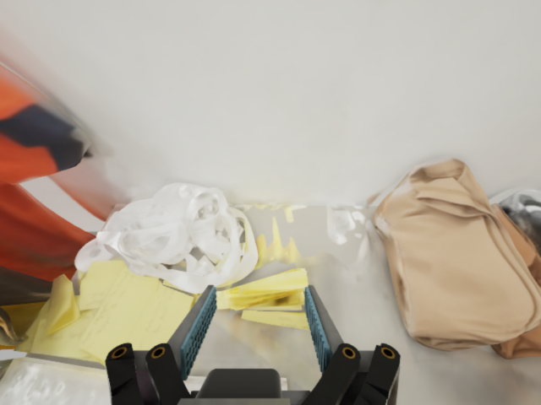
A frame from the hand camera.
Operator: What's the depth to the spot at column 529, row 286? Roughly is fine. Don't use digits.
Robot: eight inches
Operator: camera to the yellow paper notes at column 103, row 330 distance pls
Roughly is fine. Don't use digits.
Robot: nine inches
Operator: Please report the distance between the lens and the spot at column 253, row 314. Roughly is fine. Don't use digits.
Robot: ten inches
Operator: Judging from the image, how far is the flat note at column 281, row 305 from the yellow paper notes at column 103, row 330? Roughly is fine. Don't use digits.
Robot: ten inches
